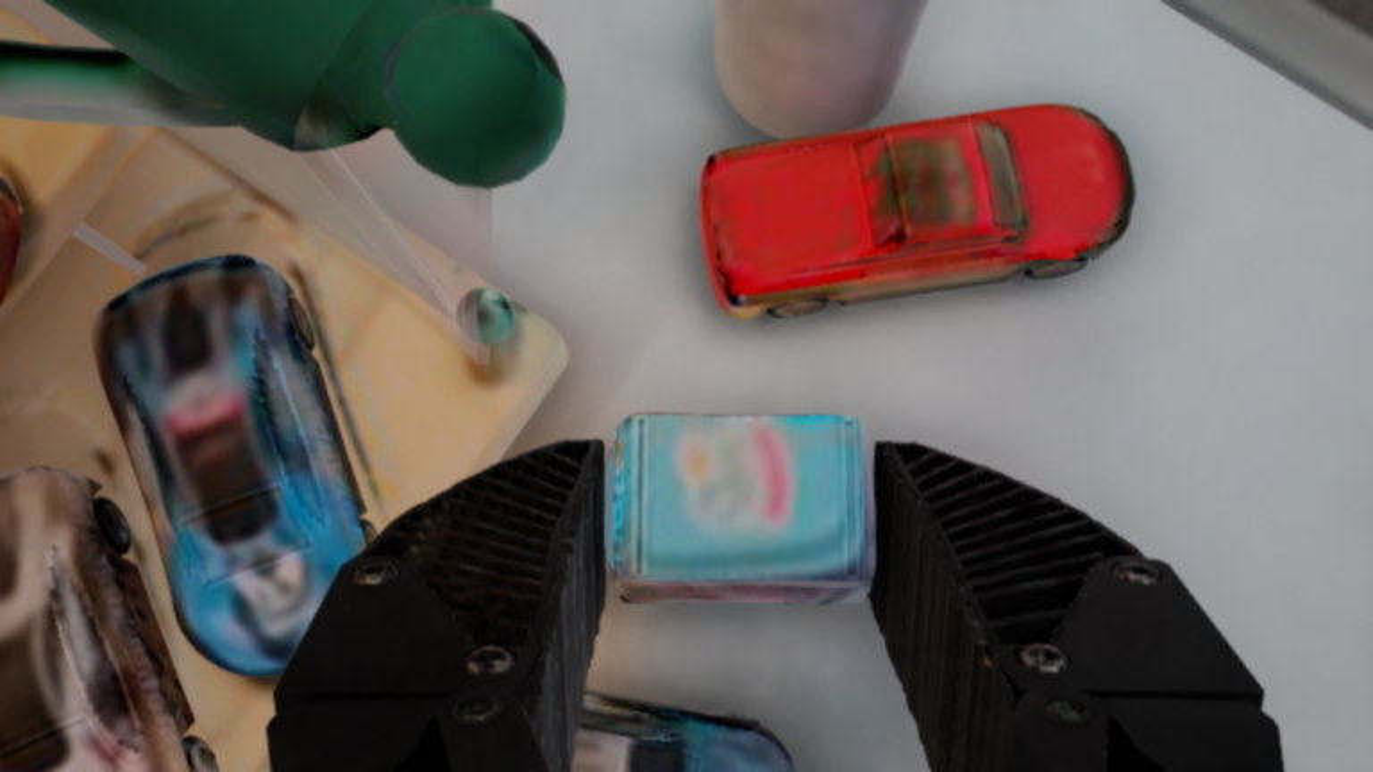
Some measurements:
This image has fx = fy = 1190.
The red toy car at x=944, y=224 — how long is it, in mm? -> 73
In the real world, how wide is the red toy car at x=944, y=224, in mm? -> 30
